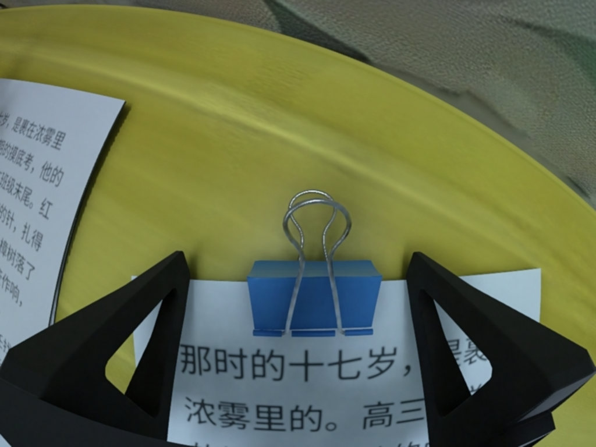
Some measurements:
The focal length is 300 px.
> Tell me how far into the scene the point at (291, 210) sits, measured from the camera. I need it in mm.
88 mm
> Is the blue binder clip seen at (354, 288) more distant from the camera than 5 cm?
yes
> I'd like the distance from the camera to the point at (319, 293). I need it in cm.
10.7 cm
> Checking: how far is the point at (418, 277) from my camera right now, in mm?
103 mm
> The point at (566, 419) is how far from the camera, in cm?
10.6 cm
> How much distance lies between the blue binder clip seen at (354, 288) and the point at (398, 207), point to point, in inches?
1.8 in
